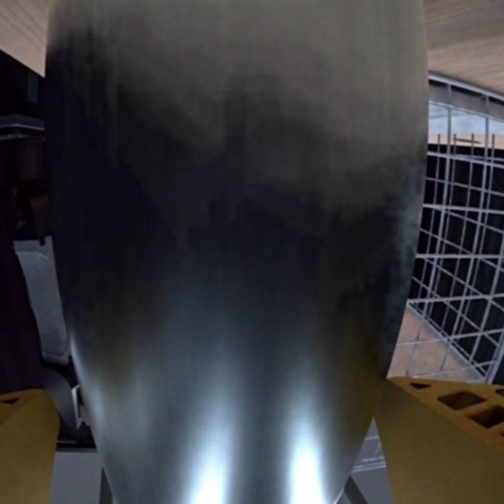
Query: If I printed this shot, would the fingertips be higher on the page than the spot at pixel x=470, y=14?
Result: no
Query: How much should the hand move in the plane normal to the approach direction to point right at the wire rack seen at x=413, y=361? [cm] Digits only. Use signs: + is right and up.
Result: +15.5, -8.6
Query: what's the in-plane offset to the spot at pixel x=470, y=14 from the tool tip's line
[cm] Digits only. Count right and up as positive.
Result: +7.3, +11.3
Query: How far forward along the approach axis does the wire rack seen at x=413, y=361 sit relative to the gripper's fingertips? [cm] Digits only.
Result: 10.8
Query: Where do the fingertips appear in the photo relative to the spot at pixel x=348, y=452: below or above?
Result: above
